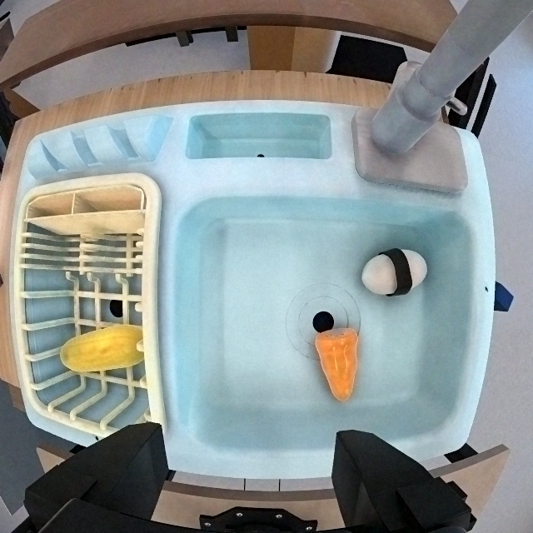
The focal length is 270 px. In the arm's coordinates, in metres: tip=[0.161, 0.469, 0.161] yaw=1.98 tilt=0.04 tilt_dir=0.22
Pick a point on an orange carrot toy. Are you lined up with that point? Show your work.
Orange carrot toy: at (334, 354)
Where the gripper would land: (260, 348)
Offset right in the picture ≈ 0.054 m
Offset up in the picture ≈ 0.003 m
Picture right, in the arm's axes = (cos(yaw), sin(yaw)) = (cos(1.98), sin(1.98)) = (-0.398, 0.917)
Picture up, in the arm's axes = (-sin(yaw), cos(yaw)) = (-0.917, -0.398)
Move = offset right × picture right + offset up × picture up = 0.054 × (-0.398, 0.917) + 0.003 × (-0.917, -0.398) = (-0.024, 0.048) m
New position = tip + move = (0.161, 0.469) + (-0.024, 0.048) = (0.137, 0.517) m
Length of the move = √((-0.024)² + 0.048²) = 0.054 m
Lined up (within 0.02 m)? 0.054 ≥ 0.02, so no
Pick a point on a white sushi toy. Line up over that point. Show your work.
White sushi toy: at (405, 264)
Where the gripper would land: (260, 348)
Offset right in the picture ≈ 0.105 m
Offset up in the picture ≈ 0.067 m
Picture right, in the arm's axes = (cos(yaw), sin(yaw)) = (cos(1.98), sin(1.98)) = (-0.398, 0.917)
Picture up, in the arm's axes = (-sin(yaw), cos(yaw)) = (-0.917, -0.398)
Move = offset right × picture right + offset up × picture up = 0.105 × (-0.398, 0.917) + 0.067 × (-0.917, -0.398) = (-0.103, 0.070) m
New position = tip + move = (0.161, 0.469) + (-0.103, 0.070) = (0.058, 0.539) m
Length of the move = √((-0.103)² + 0.070²) = 0.125 m
Lined up already (within 0.02 m)? 0.125 ≥ 0.02, so no
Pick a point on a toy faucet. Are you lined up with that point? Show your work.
Toy faucet: at (439, 165)
Where the gripper would land: (260, 348)
Offset right in the picture ≈ 0.120 m
Offset up in the picture ≈ 0.131 m
Picture right, in the arm's axes = (cos(yaw), sin(yaw)) = (cos(1.98), sin(1.98)) = (-0.398, 0.917)
Picture up, in the arm's axes = (-sin(yaw), cos(yaw)) = (-0.917, -0.398)
Move = offset right × picture right + offset up × picture up = 0.120 × (-0.398, 0.917) + 0.131 × (-0.917, -0.398) = (-0.168, 0.058) m
New position = tip + move = (0.161, 0.469) + (-0.168, 0.058) = (-0.007, 0.527) m
Length of the move = √((-0.168)² + 0.058²) = 0.178 m
Lined up (within 0.02 m)? 0.178 ≥ 0.02, so no
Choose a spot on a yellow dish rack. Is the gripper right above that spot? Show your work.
Yellow dish rack: at (94, 211)
Where the gripper would land: (260, 348)
Offset right in the picture ≈ -0.125 m
Offset up in the picture ≈ 0.107 m
Picture right, in the arm's axes = (cos(yaw), sin(yaw)) = (cos(1.98), sin(1.98)) = (-0.398, 0.917)
Picture up, in the arm's axes = (-sin(yaw), cos(yaw)) = (-0.917, -0.398)
Move = offset right × picture right + offset up × picture up = -0.125 × (-0.398, 0.917) + 0.107 × (-0.917, -0.398) = (-0.048, -0.157) m
New position = tip + move = (0.161, 0.469) + (-0.048, -0.157) = (0.113, 0.312) m
Length of the move = √((-0.048)² + (-0.157)²) = 0.164 m
Lined up (within 0.02 m)? 0.164 ≥ 0.02, so no
